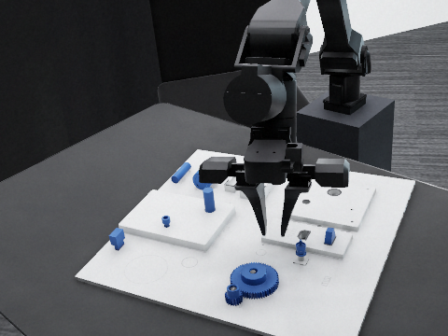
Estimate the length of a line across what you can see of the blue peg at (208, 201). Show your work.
Physical size ≈ 4.0 cm
Edges: (207, 187), (210, 212)
Size in the image = sqrt((210 - 207)^2 + (212 - 187)^2) = 25 px
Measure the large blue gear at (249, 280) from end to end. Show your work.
Physical size ≈ 6.3 cm
Edges: (229, 280), (278, 280)
Size in the image = 278 - 229 = 49 px
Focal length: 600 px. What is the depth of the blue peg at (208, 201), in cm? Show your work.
Distance from the camera = focal length * physical size / size in the image = 600 * 4.0 / 25 = 96.0 cm
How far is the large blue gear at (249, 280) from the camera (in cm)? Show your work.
Distance from the camera = focal length * physical size / size in the image = 600 * 6.3 / 49 = 77.1 cm
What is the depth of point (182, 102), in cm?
202.6
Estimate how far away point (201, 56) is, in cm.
219.5
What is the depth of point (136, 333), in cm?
74.4
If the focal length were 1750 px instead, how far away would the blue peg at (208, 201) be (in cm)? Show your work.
Distance from the camera = focal length * physical size / size in the image = 1750 * 4.0 / 25 = 280.0 cm
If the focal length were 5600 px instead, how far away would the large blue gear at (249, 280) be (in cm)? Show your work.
Distance from the camera = focal length * physical size / size in the image = 5600 * 6.3 / 49 = 720.0 cm
